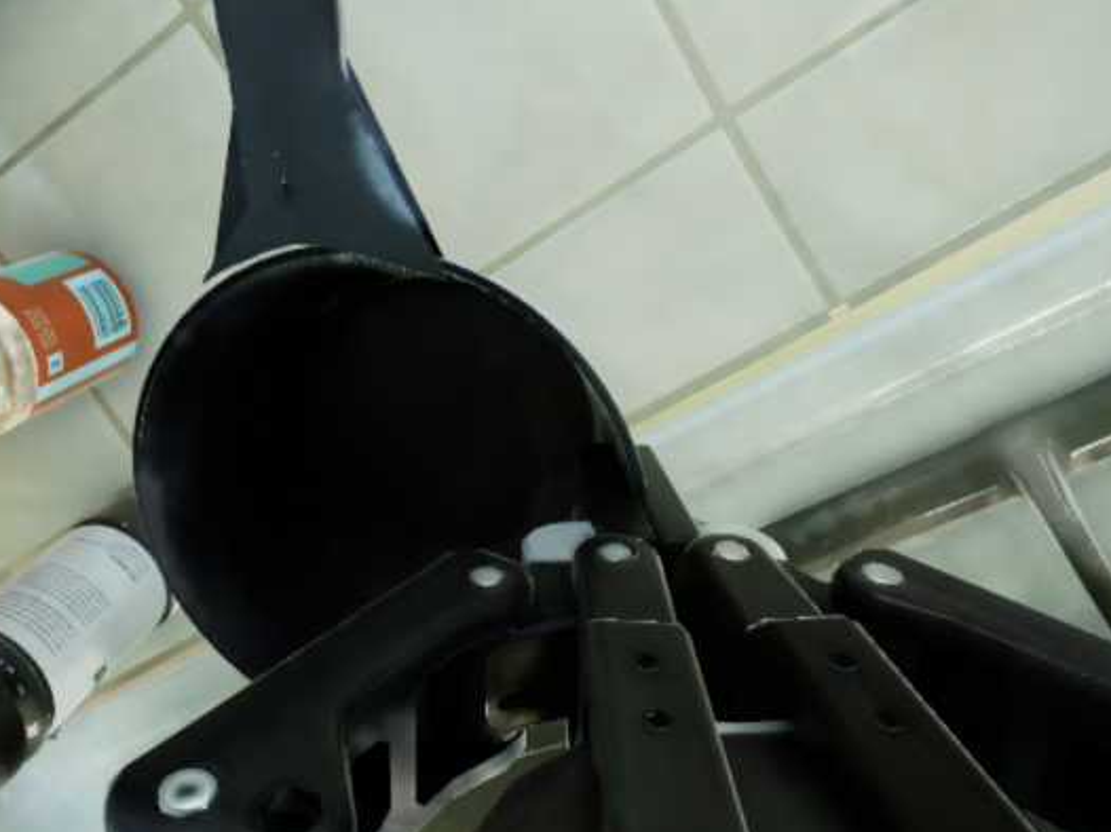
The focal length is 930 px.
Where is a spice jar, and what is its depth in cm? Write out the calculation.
Pixel: (36, 643)
Edge pixels: (22, 568), (114, 667)
Apparent size = sqrt((114 - 22)**2 + (667 - 568)**2) = 135 px
Actual size ~ 4.1 cm
Distance from the camera = focal length * actual size / apparent size = 930 * 4.1 / 135 = 28.2 cm
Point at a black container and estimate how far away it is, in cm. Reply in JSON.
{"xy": [457, 406], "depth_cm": 20.0}
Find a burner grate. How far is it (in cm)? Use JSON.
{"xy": [1036, 450], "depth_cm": 23.8}
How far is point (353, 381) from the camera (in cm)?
20.5
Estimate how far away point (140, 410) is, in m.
0.17
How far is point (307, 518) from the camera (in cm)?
20.7
